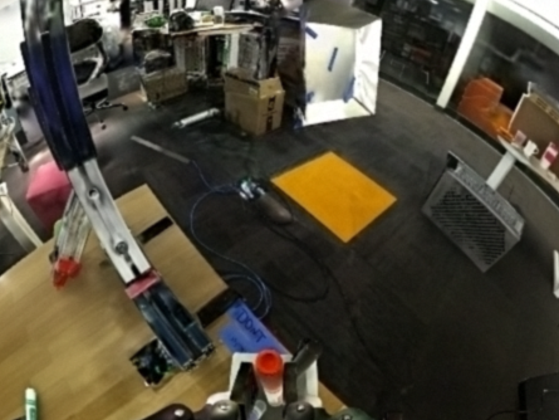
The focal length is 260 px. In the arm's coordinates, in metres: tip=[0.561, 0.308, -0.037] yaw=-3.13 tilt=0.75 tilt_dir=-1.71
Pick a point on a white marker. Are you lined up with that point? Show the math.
White marker: pixel (32, 392)
Spot straight below the gripper: (270, 379)
Gap right in the image ≈ -0.294 m
Gap up in the image ≈ -0.063 m
Image right, in the arm's axes = (cos(yaw), sin(yaw)) = (cos(-3.13), sin(-3.13)) = (-1.000, -0.012)
Image up, in the arm's axes = (-sin(yaw), cos(yaw)) = (0.012, -1.000)
Move = gap right * image right + gap up * image up = -0.294 * (-1.000, -0.012) + (-0.063) * (0.012, -1.000) = (0.293, 0.067) m
New position = tip + move = (0.561, 0.308) + (0.293, 0.067) = (0.854, 0.375) m
Length of the move = sqrt(0.293^2 + 0.067^2) = 0.301 m
Lined up (within 0.02 m)? 0.301 >= 0.02, so no
